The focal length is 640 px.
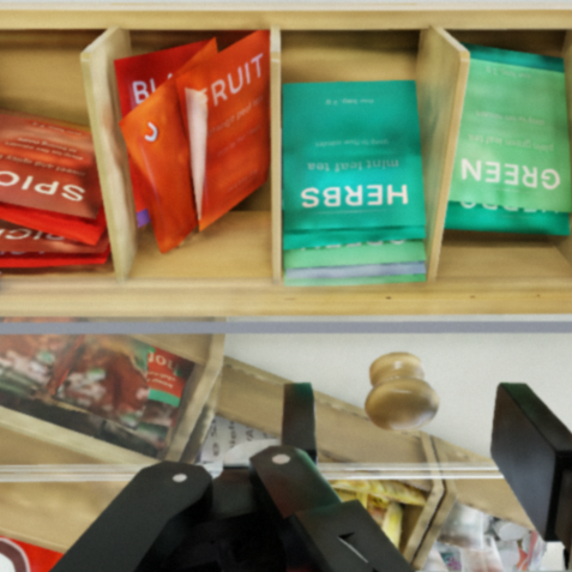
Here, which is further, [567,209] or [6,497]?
[567,209]

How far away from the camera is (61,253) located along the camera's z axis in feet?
0.93

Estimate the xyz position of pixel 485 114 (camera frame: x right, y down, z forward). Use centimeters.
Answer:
(8.9, -7.7, 28.8)

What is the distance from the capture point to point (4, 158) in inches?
10.99

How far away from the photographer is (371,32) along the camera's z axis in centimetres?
30.1

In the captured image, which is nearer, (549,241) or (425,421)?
(425,421)

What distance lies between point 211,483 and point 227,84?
208 mm

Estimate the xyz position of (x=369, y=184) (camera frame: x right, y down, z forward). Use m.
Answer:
(0.038, -0.046, 0.288)

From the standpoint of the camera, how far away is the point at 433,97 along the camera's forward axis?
274 millimetres

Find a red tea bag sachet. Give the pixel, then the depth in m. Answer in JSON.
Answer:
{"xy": [28, 158], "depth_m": 0.283}

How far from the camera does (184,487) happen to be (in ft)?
0.36

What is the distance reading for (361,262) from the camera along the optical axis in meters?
0.28

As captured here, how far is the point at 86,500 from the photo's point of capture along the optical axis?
240 millimetres

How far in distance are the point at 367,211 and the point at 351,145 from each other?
0.109ft

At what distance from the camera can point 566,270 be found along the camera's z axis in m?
0.29

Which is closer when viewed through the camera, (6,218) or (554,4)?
(6,218)

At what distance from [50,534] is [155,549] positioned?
15.0 centimetres

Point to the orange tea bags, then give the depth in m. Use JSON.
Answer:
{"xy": [178, 164], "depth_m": 0.282}

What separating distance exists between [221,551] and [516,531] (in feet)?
1.29
